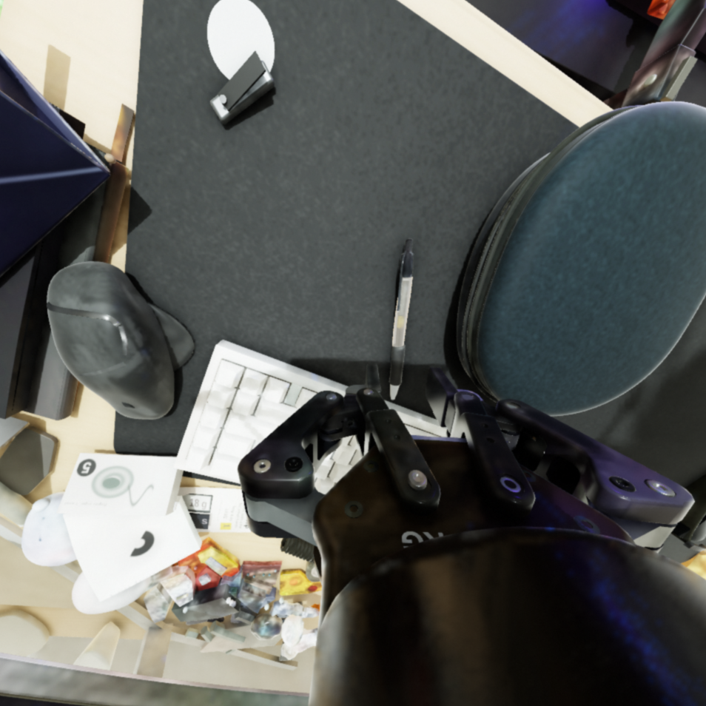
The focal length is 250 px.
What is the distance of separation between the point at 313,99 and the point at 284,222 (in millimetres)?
74

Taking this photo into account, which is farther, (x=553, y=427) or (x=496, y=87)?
(x=496, y=87)

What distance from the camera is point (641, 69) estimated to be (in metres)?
0.19

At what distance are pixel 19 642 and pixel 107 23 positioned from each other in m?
0.67

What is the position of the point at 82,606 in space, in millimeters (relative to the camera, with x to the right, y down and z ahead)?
(-260, 243, 217)

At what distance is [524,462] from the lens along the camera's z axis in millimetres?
113

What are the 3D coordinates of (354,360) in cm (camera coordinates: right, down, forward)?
(-0.1, 0.7, 22.8)

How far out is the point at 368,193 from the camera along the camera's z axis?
0.18 metres

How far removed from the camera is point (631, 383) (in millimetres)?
198

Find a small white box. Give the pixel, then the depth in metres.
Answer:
(143,493), 0.210 metres

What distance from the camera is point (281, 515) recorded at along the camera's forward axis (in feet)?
0.24

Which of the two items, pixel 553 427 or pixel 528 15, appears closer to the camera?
pixel 553 427

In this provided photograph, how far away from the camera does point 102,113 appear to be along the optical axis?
152mm

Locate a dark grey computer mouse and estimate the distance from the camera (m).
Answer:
(132, 379), 0.162 m

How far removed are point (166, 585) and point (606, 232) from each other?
0.52 meters

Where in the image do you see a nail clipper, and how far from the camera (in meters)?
[232,99], 0.148 meters

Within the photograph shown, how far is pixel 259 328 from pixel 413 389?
0.513ft

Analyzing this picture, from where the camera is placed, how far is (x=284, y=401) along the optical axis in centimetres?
20.9

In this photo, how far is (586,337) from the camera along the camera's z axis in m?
0.17

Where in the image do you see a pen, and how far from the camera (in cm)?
[394, 390], 23.4 cm
